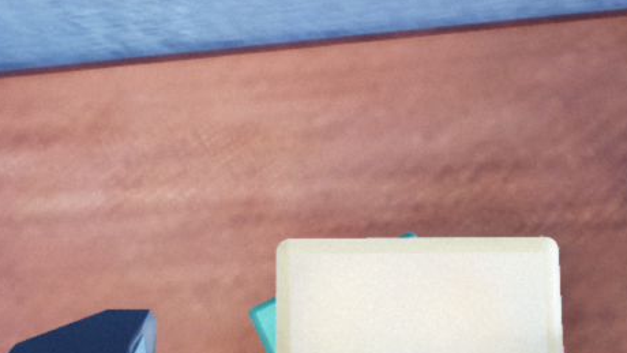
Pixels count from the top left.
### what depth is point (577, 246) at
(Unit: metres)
0.265

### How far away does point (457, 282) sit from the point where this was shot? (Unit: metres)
0.148

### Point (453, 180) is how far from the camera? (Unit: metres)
0.269

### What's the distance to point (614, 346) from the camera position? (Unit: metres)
0.262

